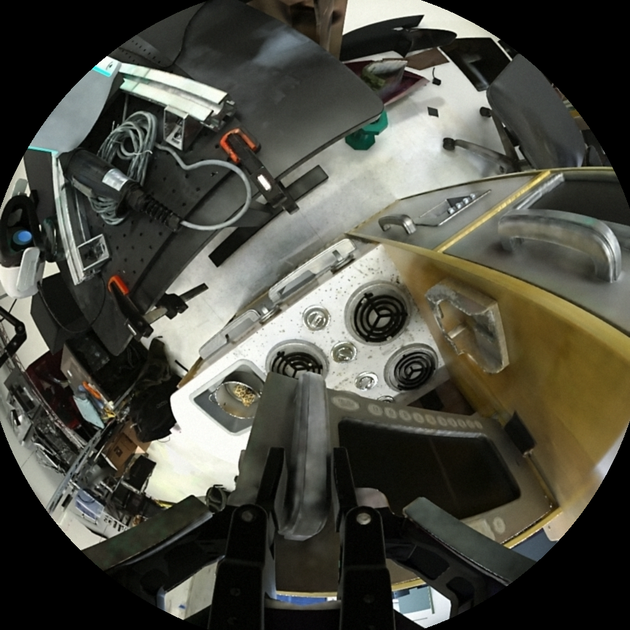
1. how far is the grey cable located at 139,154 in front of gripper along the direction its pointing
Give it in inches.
4.2 inches.
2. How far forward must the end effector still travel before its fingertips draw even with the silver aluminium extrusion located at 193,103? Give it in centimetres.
8.3 centimetres.
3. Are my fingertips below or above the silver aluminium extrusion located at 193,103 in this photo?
Below.
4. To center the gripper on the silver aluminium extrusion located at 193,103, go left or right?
Left.
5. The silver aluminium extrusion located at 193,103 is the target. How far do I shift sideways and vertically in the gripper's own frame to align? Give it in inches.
Left 4.9 inches, up 11.1 inches.
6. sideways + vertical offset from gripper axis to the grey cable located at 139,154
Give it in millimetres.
Left 207 millimetres, up 252 millimetres.
